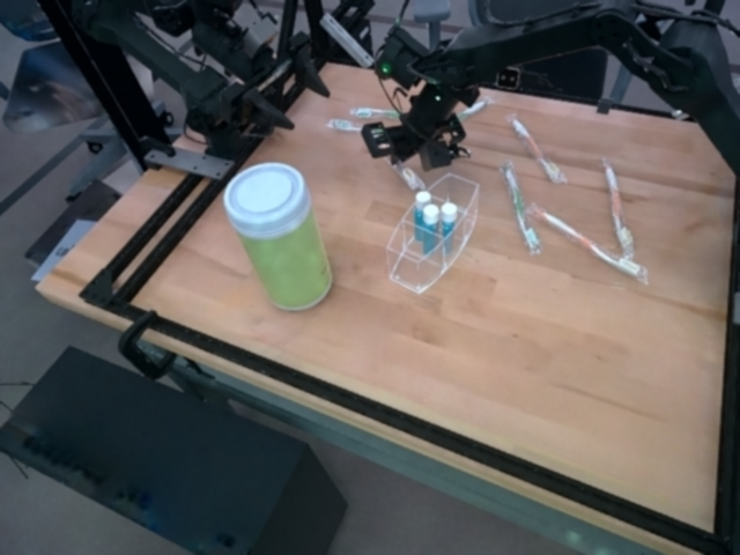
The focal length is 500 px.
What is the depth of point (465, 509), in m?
1.34
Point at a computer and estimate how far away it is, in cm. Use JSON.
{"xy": [209, 471], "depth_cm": 91.3}
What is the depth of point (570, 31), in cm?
55.0
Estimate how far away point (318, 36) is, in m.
1.09
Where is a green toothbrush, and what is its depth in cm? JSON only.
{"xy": [526, 231], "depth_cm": 78.7}
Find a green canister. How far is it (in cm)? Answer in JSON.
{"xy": [272, 239], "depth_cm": 62.2}
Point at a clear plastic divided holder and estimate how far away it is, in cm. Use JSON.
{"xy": [411, 261], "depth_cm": 70.2}
